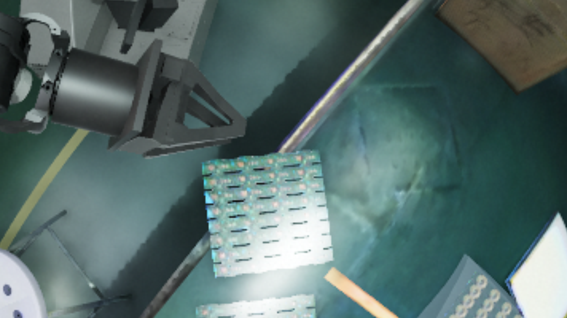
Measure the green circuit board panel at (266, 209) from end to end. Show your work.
Actual size ~ 13.0 cm
Edges: (260, 155), (274, 268)
Size in the image = sqrt((274 - 260)**2 + (268 - 155)**2) = 114 px
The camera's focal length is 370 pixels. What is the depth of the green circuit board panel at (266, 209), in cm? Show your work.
Depth = focal length * actual size / size in the image = 370 * 13.0 / 114 = 42.2 cm
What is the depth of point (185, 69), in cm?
24.8
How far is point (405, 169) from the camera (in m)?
0.450
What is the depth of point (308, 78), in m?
1.257
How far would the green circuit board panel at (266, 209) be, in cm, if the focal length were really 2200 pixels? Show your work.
Depth = focal length * actual size / size in the image = 2200 * 13.0 / 114 = 250.9 cm
